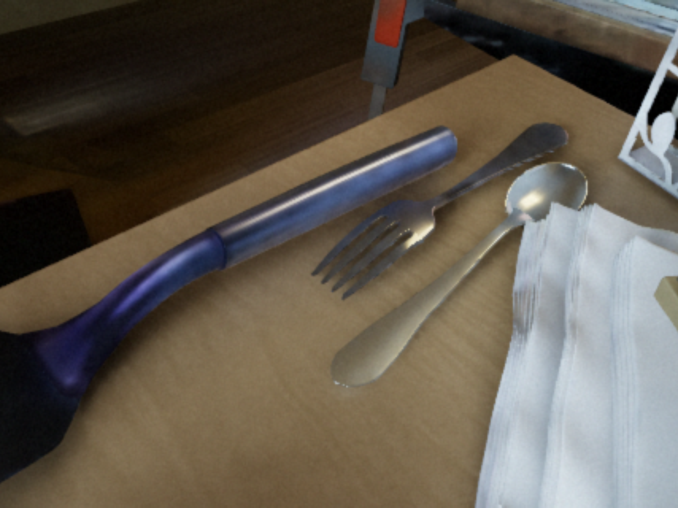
How far off is the metal spoon at pixel x=365, y=364 from whoever took this picture?
Approximately 29.4 centimeters.
Calculate the distance from the spatula at pixel x=13, y=416 to the white napkin holder at pixel x=654, y=161.
Approximately 37.7 centimeters.
Report the depth value at the spatula at pixel x=13, y=416.
Approximately 25.0 centimeters.
